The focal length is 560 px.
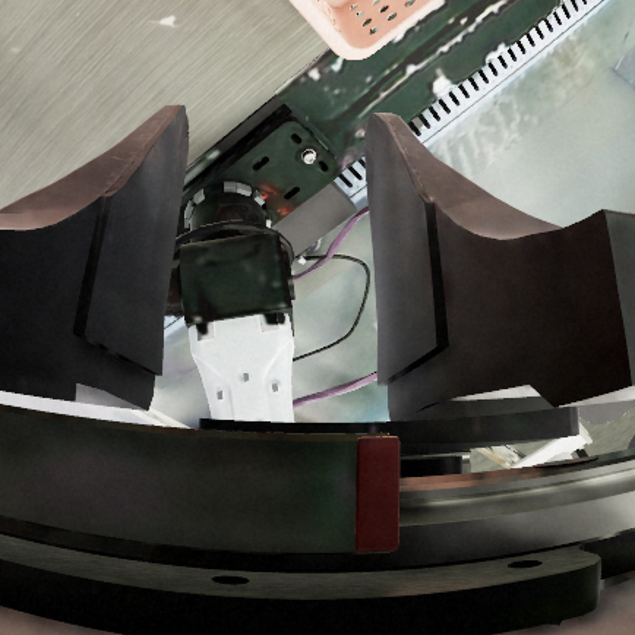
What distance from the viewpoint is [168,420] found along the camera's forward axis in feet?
2.331

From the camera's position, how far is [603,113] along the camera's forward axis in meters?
0.492

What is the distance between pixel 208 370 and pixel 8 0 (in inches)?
11.76

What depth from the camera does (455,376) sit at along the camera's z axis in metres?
0.079

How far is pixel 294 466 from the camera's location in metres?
0.035

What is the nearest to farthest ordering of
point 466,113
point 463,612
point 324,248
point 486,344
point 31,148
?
point 463,612 < point 486,344 < point 31,148 < point 466,113 < point 324,248

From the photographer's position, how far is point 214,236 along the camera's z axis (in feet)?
1.324

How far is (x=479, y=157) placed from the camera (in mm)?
498

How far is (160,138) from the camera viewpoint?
0.111 metres

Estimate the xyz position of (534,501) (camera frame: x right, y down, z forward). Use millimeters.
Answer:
(17, 15, 41)

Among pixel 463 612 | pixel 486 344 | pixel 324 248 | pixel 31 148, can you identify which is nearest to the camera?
pixel 463 612

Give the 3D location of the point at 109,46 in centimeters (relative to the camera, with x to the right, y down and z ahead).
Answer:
(-15.5, -19.5, 35.8)

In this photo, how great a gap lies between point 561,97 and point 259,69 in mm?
288

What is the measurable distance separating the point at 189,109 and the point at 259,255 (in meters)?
0.149

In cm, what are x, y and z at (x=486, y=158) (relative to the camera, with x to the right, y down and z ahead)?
(16.2, -14.3, 50.1)

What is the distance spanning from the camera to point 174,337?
594 millimetres

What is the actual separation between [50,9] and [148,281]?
338mm

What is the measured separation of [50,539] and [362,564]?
0.073 ft

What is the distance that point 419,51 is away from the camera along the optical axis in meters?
0.408

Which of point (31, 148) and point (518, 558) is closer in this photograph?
point (518, 558)

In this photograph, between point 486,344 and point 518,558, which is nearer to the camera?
point 518,558

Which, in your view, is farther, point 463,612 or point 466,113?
point 466,113
